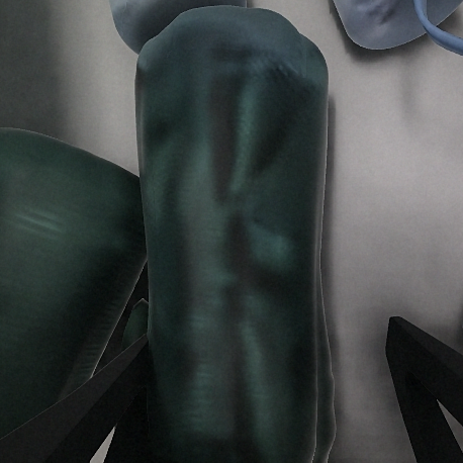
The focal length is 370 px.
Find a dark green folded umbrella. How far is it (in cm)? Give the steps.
Position in the image: (197, 79)
Edges: (145, 236), (321, 232)
Size in pixels = √((321 − 145)² + (236 − 232)²) = 176 px
True size ≈ 4.8 cm
Depth = focal length × true size / size in pixels = 370 × 4.8 / 176 = 10.1 cm
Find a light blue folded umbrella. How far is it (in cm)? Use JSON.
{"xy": [394, 3], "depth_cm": 11.8}
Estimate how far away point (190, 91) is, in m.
0.098
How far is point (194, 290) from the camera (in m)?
0.091
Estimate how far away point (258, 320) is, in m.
0.091
